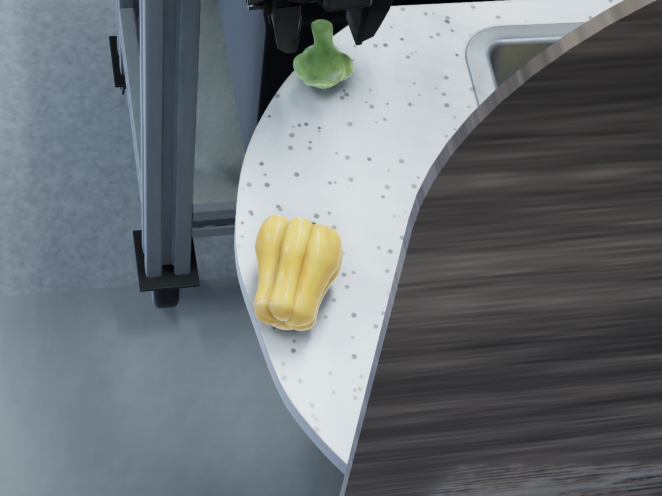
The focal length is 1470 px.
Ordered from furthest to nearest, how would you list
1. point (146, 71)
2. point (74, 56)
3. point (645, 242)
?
1. point (74, 56)
2. point (146, 71)
3. point (645, 242)

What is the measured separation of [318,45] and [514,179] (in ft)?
1.52

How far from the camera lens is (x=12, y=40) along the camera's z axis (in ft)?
5.40

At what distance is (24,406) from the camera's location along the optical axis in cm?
139.3

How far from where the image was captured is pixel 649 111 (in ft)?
1.43

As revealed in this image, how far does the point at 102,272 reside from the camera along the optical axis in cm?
148.6

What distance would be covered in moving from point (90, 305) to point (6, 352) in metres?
0.10

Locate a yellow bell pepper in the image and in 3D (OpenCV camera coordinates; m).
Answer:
(306, 274), at (-0.013, 0.014, 0.797)

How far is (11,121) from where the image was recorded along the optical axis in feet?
5.19

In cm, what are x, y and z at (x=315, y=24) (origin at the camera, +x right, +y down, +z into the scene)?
(-1.0, -13.7, 89.8)

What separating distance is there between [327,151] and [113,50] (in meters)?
0.69

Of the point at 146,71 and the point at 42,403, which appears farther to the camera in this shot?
the point at 42,403

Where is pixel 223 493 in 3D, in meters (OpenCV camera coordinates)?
(-0.100, 0.228, 1.363)

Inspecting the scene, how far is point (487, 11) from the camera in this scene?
977 mm

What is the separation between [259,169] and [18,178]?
0.72 metres

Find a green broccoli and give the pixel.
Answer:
(326, 72)

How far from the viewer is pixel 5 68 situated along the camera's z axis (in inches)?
63.87

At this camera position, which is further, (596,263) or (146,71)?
(146,71)

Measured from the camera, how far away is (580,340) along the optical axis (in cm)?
55.0
